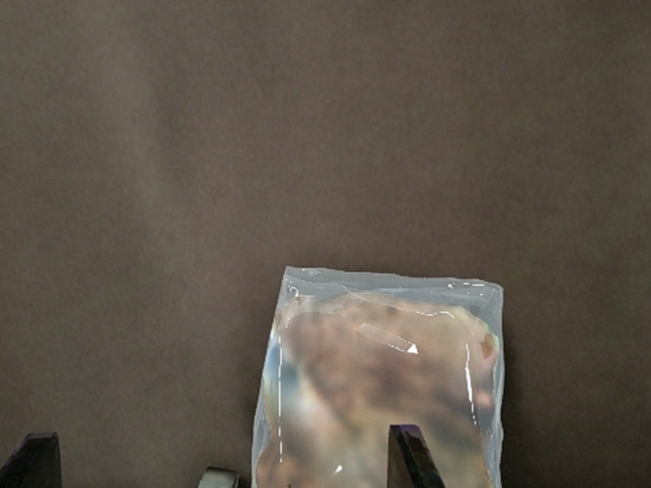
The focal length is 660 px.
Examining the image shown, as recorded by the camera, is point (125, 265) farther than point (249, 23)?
Yes

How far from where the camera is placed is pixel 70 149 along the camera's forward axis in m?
0.212

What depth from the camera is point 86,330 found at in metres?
0.228

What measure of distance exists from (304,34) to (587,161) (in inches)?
3.67

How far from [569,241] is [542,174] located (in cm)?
2.3

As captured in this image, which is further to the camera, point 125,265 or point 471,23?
point 125,265

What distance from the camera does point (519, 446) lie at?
22.5 centimetres

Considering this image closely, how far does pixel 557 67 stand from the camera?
7.61 inches

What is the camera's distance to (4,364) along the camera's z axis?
23.4 cm

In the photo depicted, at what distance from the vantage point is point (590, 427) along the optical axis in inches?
8.71

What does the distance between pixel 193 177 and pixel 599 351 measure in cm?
14.2

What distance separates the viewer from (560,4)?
0.189m

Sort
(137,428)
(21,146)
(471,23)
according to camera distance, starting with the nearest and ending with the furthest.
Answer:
(471,23)
(21,146)
(137,428)

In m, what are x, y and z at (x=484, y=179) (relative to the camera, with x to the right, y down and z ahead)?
(0.049, -0.020, 0.203)

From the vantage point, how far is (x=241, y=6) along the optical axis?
19.6cm

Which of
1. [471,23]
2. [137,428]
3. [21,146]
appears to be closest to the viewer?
[471,23]

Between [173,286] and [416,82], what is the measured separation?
10.3 centimetres

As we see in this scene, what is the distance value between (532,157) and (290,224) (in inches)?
3.05

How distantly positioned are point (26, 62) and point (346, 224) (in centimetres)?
11.2

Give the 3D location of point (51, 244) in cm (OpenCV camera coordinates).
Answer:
(-9.2, 0.0, 22.1)

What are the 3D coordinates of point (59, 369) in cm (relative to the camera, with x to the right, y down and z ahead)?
(-9.4, 4.4, 23.2)

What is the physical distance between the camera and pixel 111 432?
23.7 cm

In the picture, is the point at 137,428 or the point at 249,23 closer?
the point at 249,23
